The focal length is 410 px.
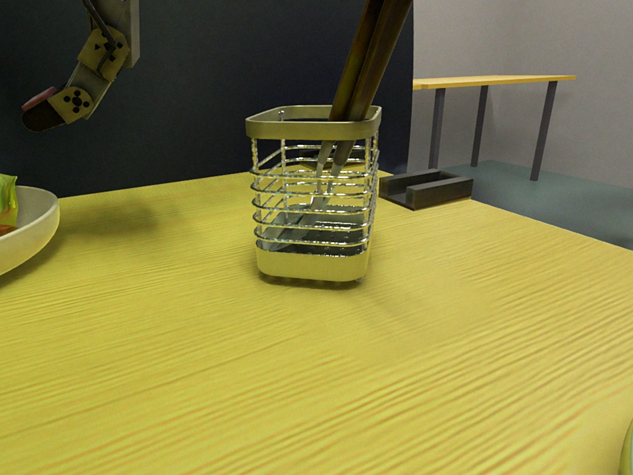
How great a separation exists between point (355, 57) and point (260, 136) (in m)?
0.07

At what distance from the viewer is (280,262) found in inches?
10.15

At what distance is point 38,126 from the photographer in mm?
278

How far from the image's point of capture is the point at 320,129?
22.1 cm

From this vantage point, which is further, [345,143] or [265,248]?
[265,248]

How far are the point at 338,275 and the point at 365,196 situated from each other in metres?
0.05

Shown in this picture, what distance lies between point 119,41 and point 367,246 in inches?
7.92

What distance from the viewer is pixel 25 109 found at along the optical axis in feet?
0.89

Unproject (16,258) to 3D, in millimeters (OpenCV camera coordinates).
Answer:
(-202, 14, 269)

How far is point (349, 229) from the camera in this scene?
241 mm

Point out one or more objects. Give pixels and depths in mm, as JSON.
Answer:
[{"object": "white bowl", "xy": [29, 221], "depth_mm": 362}, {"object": "wire cutlery holder", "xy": [328, 254], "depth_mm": 288}]

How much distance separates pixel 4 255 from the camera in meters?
0.26

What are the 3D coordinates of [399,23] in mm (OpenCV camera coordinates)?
(35, -90, 175)

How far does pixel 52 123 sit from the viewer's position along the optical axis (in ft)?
0.92

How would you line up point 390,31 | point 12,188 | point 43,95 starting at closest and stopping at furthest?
1. point 390,31
2. point 43,95
3. point 12,188

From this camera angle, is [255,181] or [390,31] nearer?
[390,31]

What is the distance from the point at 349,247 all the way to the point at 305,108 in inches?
4.40

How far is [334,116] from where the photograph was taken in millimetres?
226
